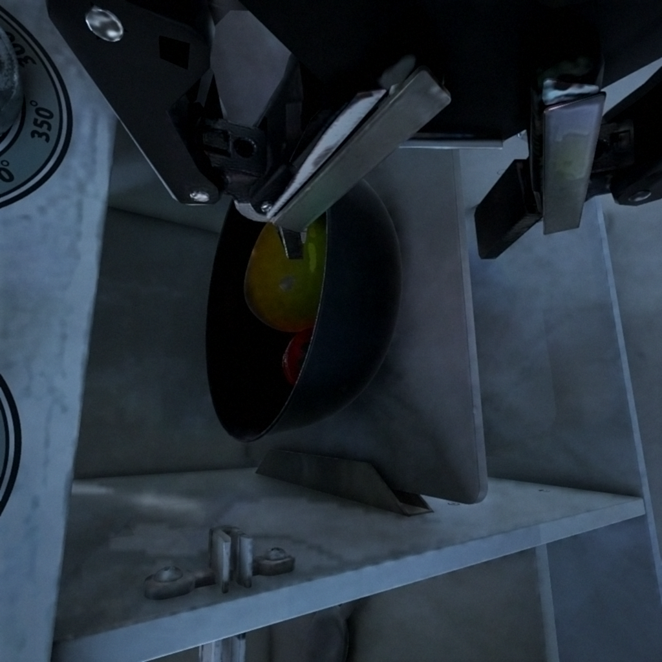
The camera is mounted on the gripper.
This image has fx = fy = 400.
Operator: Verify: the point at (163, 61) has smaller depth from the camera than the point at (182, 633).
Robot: yes
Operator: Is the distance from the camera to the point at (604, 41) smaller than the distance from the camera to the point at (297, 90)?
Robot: yes
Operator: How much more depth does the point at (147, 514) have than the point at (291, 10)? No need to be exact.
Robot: around 13 cm
